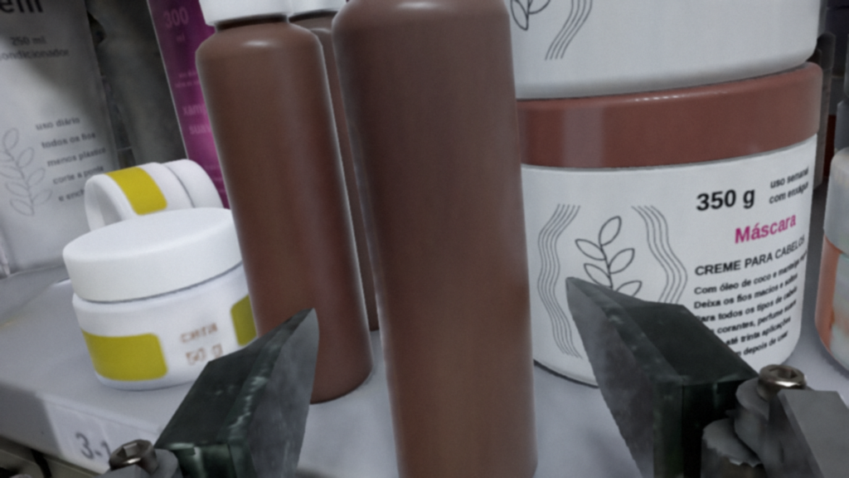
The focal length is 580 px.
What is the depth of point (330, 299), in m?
0.170
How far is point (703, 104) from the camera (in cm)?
13.4
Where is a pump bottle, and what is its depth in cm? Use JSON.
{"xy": [408, 125], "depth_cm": 10.2}
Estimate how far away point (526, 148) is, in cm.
15.9
